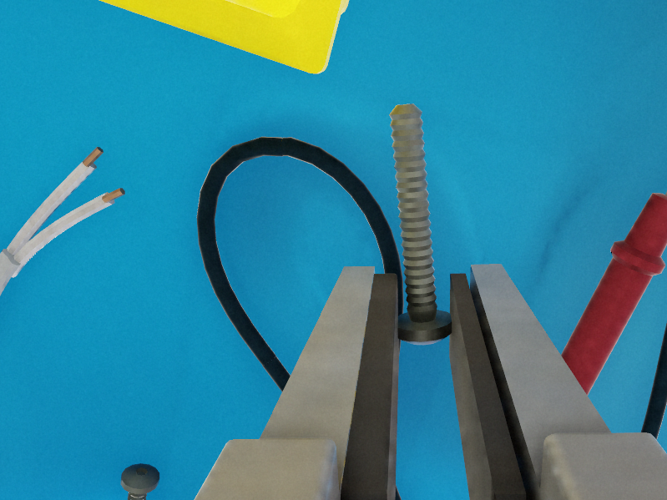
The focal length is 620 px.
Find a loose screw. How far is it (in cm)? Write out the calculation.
Location: (421, 309)
Edge pixels: (416, 106), (425, 344)
Size in the image = √((425 − 416)² + (344 − 106)²) = 238 px
Real size ≈ 2.8 cm
Distance from the camera = focal length × real size ÷ size in the image = 620 × 2.8 ÷ 238 = 7.3 cm
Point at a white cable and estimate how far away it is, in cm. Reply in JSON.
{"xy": [22, 241], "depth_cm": 12.1}
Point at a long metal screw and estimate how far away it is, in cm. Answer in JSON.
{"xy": [133, 484], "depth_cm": 13.4}
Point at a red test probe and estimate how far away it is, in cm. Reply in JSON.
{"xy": [611, 310], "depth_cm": 11.2}
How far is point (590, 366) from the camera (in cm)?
11.6
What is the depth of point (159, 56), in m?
0.11
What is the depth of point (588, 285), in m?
0.12
